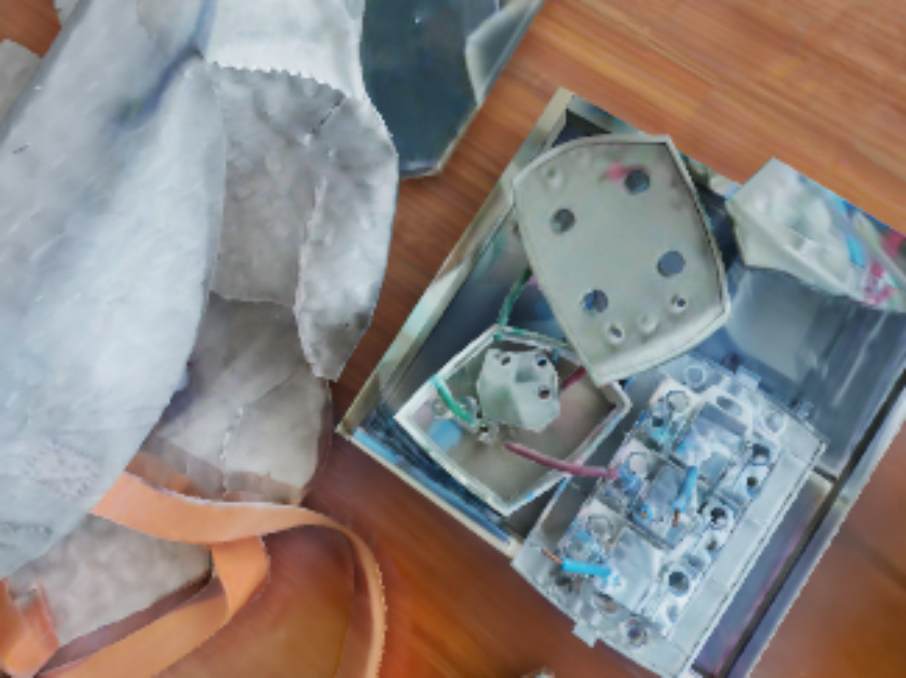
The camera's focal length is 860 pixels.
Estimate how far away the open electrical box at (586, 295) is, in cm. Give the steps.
True size ≈ 14.0 cm
Edge pixels: (456, 479), (682, 162)
Apparent size = √((682 − 456)² + (479 − 162)²) = 389 px
Distance from the camera = focal length × true size / apparent size = 860 × 14.0 / 389 = 31.0 cm
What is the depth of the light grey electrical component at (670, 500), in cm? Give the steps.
True size ≈ 11.1 cm
Edge pixels: (583, 641), (751, 371)
Apparent size = √((751 − 583)² + (641 − 371)²) = 318 px
Distance from the camera = focal length × true size / apparent size = 860 × 11.1 / 318 = 30.0 cm
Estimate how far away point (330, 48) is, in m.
0.333
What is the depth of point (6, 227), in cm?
34.8
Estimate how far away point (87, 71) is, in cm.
36.4
